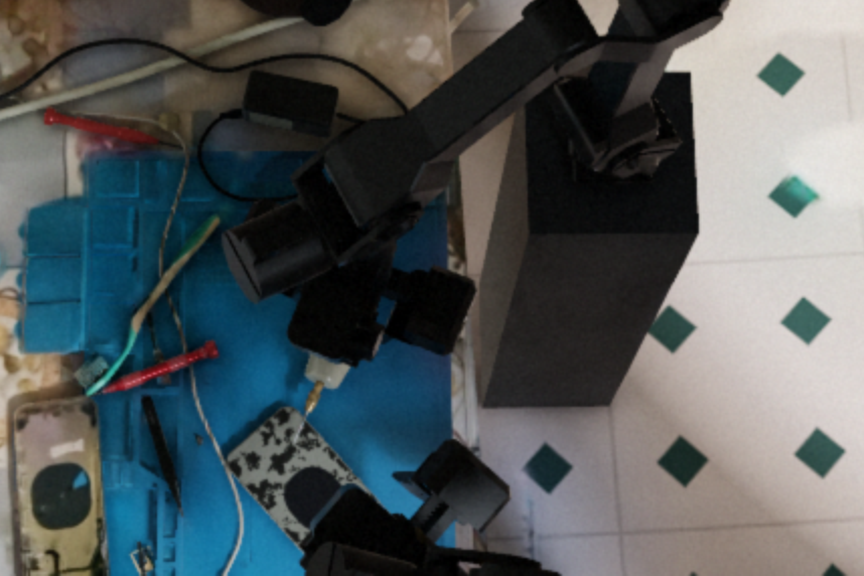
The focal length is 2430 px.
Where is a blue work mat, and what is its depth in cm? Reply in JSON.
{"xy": [125, 248], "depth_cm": 197.4}
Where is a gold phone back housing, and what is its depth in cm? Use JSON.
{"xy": [49, 427], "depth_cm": 192.7}
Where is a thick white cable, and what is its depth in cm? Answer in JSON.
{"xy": [174, 59], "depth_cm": 201.5}
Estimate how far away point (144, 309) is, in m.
1.941
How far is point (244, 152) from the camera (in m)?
1.996
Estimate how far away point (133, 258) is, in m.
1.965
